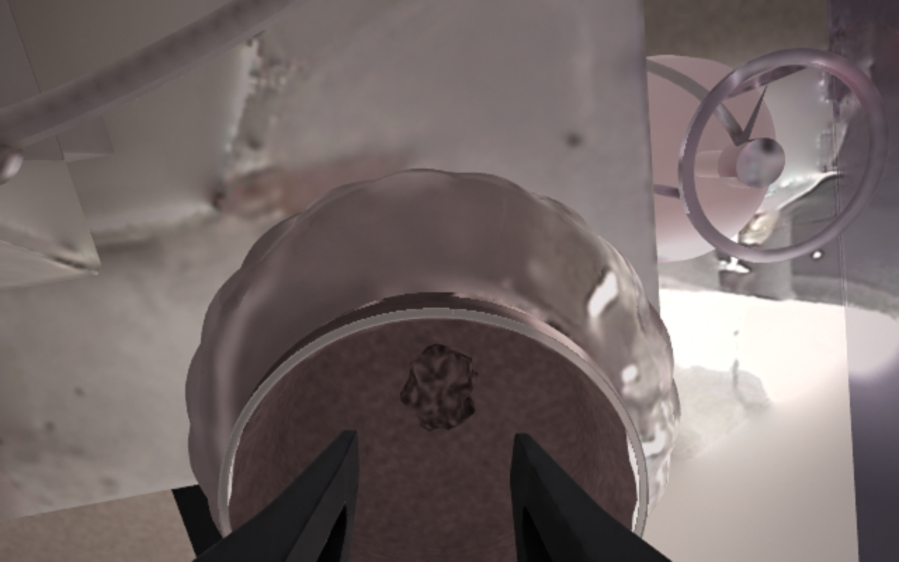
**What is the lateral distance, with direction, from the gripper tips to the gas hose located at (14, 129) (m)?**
0.131 metres to the left to line up with the gas hose located at (14, 129).

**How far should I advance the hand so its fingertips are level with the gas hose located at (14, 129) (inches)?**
2.9 inches along the approach axis.

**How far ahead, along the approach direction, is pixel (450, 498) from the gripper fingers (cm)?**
Estimated 3.1 centimetres.

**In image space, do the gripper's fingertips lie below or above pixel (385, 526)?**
The gripper's fingertips appear above pixel (385, 526) in the photo.

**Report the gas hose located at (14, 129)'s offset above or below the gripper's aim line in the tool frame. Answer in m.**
For the arm to point straight at the gas hose located at (14, 129), its up/down shift in gripper coordinates is 0.062 metres up.

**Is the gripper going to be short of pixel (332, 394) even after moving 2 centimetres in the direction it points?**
yes

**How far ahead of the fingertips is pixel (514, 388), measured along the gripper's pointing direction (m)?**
About 0.038 metres.

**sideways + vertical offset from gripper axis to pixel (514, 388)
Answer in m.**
The in-plane displacement from the gripper axis to pixel (514, 388) amounts to 0.024 metres to the right and 0.011 metres down.

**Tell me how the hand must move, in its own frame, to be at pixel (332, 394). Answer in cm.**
Measured from the fingertips in the end effector's frame, pixel (332, 394) lies 3.2 centimetres to the left, 1.2 centimetres down and 3.7 centimetres forward.

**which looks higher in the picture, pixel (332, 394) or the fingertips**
In the picture, pixel (332, 394) appears higher than the fingertips.

